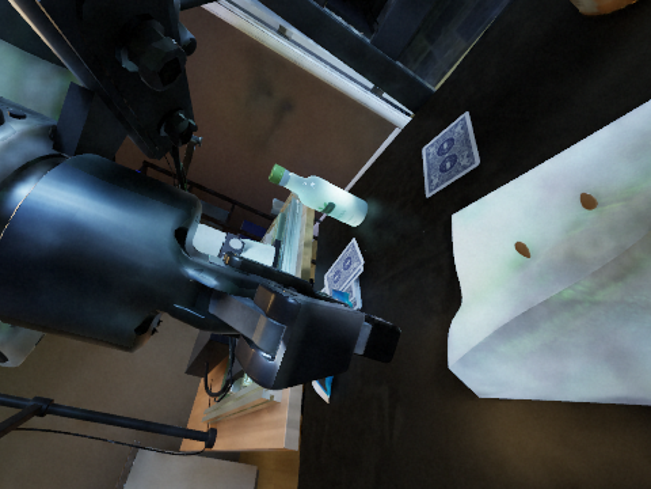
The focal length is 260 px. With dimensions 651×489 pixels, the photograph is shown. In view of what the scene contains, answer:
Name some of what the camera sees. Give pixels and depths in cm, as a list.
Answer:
- single playing card (460,141): 31.9 cm
- green capped bottle (313,188): 39.7 cm

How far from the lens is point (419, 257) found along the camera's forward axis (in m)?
0.304

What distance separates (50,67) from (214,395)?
80.7 cm

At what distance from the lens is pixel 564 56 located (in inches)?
10.09

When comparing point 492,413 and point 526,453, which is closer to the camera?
point 526,453

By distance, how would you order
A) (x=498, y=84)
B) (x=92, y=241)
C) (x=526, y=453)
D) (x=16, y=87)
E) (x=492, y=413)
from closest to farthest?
(x=92, y=241)
(x=16, y=87)
(x=526, y=453)
(x=492, y=413)
(x=498, y=84)

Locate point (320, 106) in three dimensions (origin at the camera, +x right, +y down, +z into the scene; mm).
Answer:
(-81, -930, 1793)

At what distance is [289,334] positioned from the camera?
0.073m

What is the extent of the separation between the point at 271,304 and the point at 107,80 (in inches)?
3.89

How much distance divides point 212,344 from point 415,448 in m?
0.718

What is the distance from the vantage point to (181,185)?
198mm

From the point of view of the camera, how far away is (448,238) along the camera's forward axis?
28.2cm

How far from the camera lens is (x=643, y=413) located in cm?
14.7

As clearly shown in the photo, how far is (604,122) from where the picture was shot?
8.31 inches

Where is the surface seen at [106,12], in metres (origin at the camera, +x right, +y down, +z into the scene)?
(-0.062, -0.065, 0.064)

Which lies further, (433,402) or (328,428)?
(328,428)

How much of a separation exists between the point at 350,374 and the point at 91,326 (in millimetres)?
296

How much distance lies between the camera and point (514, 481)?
171mm
